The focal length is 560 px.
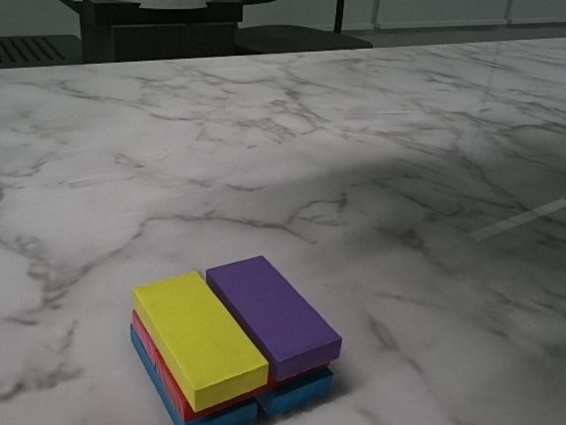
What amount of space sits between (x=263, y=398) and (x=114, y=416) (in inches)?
1.49

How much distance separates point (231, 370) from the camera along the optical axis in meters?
0.13

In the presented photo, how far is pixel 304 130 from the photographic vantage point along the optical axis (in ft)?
1.11

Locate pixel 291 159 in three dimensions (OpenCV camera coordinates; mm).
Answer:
(5, -28, 299)

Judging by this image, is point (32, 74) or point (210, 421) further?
point (32, 74)

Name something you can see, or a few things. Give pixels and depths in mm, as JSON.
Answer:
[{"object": "yellow block", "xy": [210, 332], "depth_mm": 143}]

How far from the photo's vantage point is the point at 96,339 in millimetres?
167

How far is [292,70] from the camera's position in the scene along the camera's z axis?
1.531 feet

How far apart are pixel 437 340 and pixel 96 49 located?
0.58 meters

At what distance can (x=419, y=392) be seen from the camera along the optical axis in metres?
0.16

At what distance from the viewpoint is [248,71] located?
45.3 cm

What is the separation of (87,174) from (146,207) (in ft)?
0.14

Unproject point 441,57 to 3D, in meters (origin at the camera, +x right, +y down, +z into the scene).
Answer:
(0.158, -0.155, 0.558)

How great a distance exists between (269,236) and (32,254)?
8.8 centimetres

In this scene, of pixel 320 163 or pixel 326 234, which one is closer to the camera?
pixel 326 234

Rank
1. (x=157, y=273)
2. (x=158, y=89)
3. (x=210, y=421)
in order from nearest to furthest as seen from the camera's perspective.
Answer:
(x=210, y=421) < (x=157, y=273) < (x=158, y=89)

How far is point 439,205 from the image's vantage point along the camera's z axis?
264mm

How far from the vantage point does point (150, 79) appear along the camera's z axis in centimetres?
41.1
